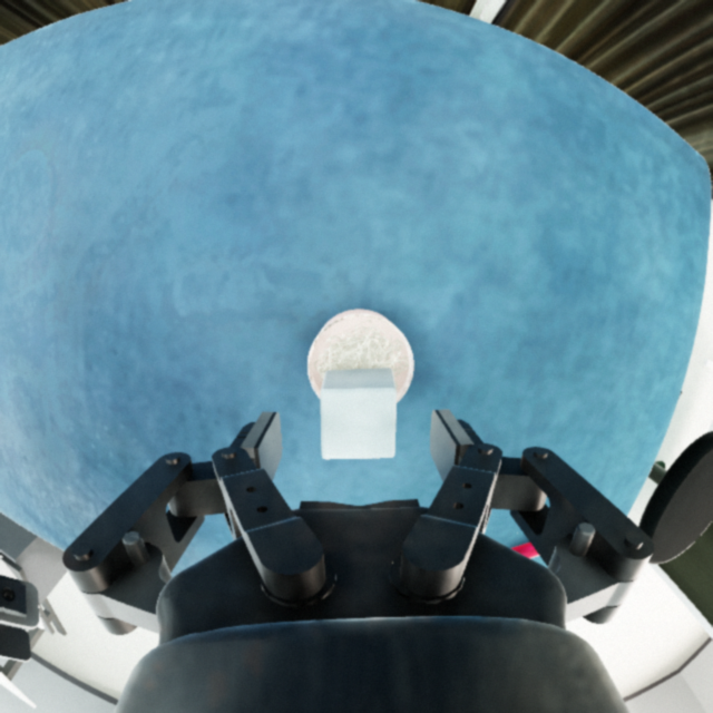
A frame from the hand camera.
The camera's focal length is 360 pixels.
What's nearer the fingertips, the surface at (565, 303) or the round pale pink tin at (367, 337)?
round pale pink tin at (367, 337)

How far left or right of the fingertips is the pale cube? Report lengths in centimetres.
right: 0.7

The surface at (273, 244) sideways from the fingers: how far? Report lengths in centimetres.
left: 5.2

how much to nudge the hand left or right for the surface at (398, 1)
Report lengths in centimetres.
right: 3.4

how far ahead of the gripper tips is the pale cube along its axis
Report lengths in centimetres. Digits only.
1.4

